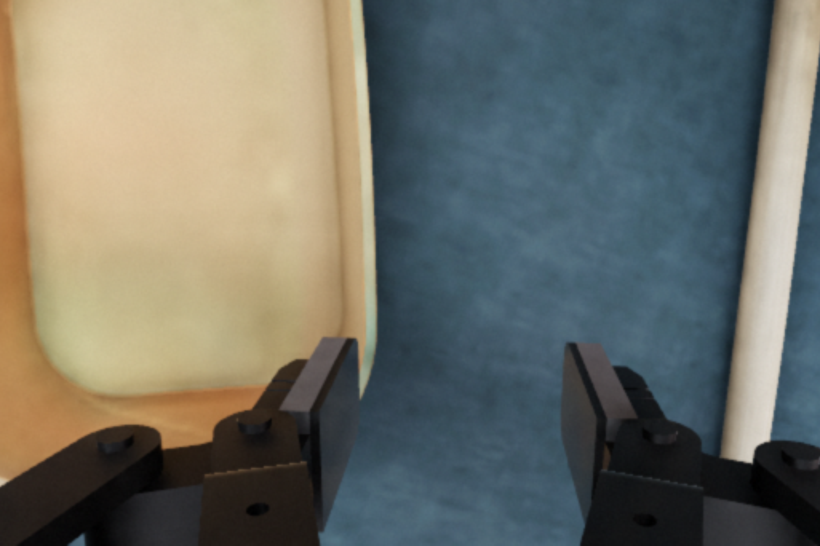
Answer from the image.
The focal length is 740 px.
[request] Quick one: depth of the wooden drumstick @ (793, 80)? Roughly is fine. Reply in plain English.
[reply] Its depth is about 23 centimetres.
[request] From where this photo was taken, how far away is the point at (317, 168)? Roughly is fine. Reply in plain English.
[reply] I'd estimate 23 centimetres.
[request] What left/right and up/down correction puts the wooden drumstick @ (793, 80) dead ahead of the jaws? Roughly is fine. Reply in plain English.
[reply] Shift it 10 centimetres to the right and 6 centimetres up.
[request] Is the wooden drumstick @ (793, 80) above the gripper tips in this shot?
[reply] Yes.
